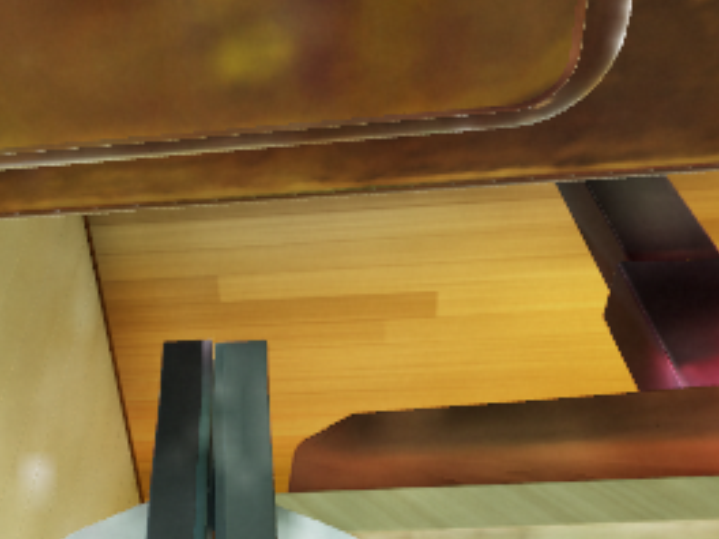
The spot at pixel column 352, row 9 is at a depth of 5.6 inches.
The spot at pixel column 412, row 53 is at a depth of 5.8 inches.
The spot at pixel column 219, row 355 is at a depth of 4.4 inches.
The spot at pixel column 423, row 181 is at a depth of 12.2 inches.
